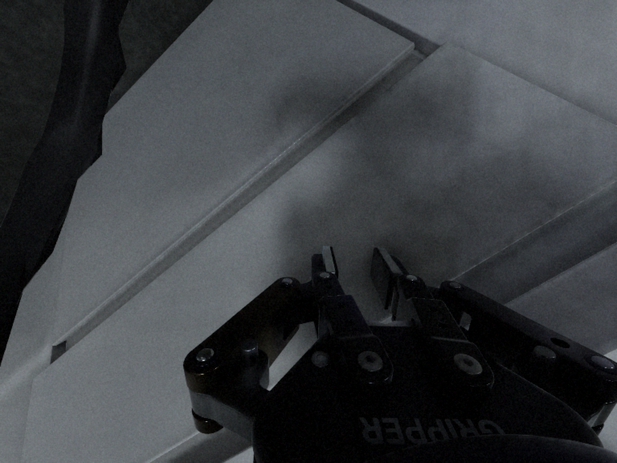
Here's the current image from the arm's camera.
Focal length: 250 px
> Tell me how much more distant the spot at pixel (15,97) is than the flat rectangular panel at (321,58). Answer in meters.
The spot at pixel (15,97) is farther by 0.313 m.
> Compute the depth of the spot at pixel (476,95) in camera coordinates. Answer in meters.
0.182 m, roughly.
> Tell me if the spot at pixel (44,15) is nearer to the camera than 0.4 m. Return a boolean.
False
> Tell me how far into the scene the spot at pixel (177,350) sits, measured from the camera. Answer in meters.
The camera is 0.230 m from the spot at pixel (177,350).
> Depth to the spot at pixel (320,194), please. Answer in meters.
Roughly 0.216 m from the viewpoint.
> I want to know how far the spot at pixel (431,174) is from the camera. Answer in meters.
Close to 0.177 m.
> In the actual world, the flat rectangular panel at (321,58) is how far from the spot at pixel (91,354)? Answer in meters.
Looks like 0.435 m.
> Distance of the spot at pixel (91,354) from the lens? Answer in meters.
Its depth is about 0.288 m.
